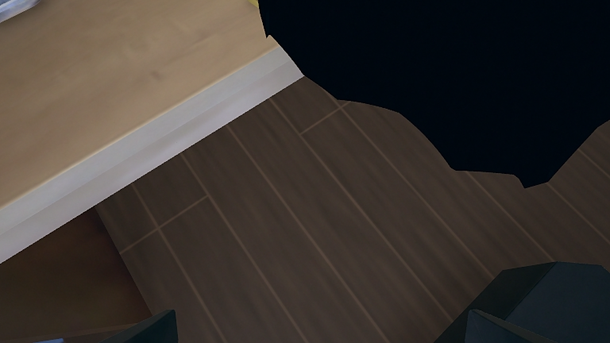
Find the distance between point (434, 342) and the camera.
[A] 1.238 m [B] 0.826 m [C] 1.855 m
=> [B] 0.826 m
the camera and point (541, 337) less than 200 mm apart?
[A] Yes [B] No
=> [A] Yes
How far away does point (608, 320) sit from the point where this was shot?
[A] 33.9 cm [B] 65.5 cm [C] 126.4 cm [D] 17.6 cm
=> [B] 65.5 cm
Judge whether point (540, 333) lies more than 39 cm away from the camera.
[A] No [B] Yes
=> [B] Yes
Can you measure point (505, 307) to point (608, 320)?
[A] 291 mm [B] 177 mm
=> [B] 177 mm
